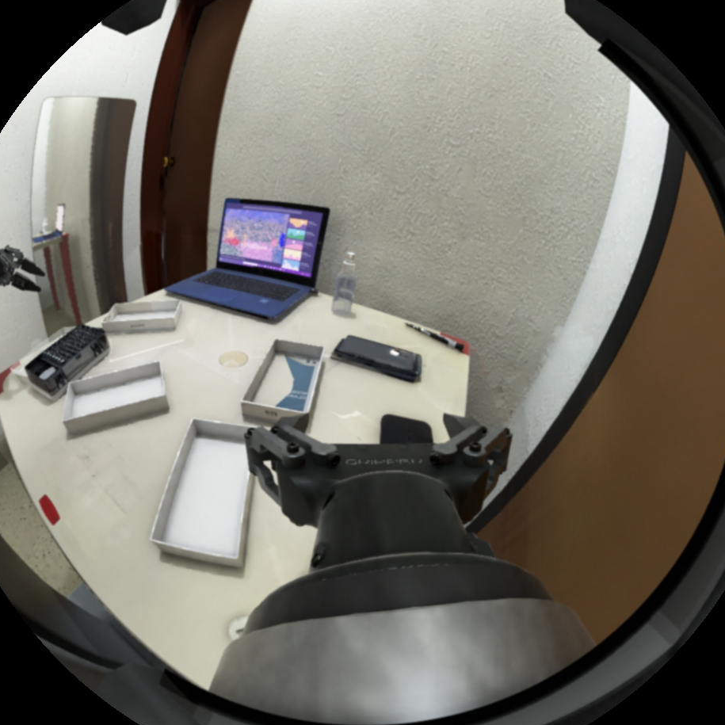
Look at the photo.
Which of these two is further from the camera: the blue laptop at 249,283, the dark smartphone at 399,357?
1) the dark smartphone
2) the blue laptop
2
Which of these two is further from the camera: the point at 337,25, the open white box at 130,397?
1) the open white box at 130,397
2) the point at 337,25
2
Which of these two is further from the camera: the point at 149,547, the black screwdriver bit case at 82,347?
1) the black screwdriver bit case at 82,347
2) the point at 149,547
1
